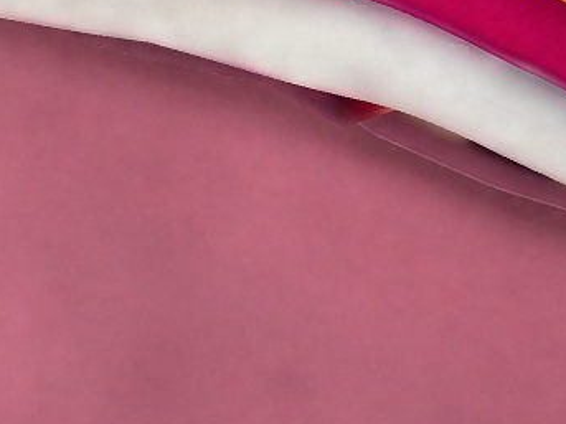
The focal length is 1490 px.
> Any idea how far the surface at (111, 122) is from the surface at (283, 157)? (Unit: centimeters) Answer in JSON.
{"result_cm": 3.7}
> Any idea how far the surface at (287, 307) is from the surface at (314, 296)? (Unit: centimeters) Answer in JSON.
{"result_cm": 0.6}
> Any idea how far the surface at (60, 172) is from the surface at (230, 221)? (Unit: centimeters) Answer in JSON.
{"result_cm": 3.6}
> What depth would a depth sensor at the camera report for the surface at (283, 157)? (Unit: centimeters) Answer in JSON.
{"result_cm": 31.3}
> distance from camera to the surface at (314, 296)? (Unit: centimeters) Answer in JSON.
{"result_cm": 29.9}
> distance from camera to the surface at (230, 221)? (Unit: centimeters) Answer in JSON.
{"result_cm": 30.4}
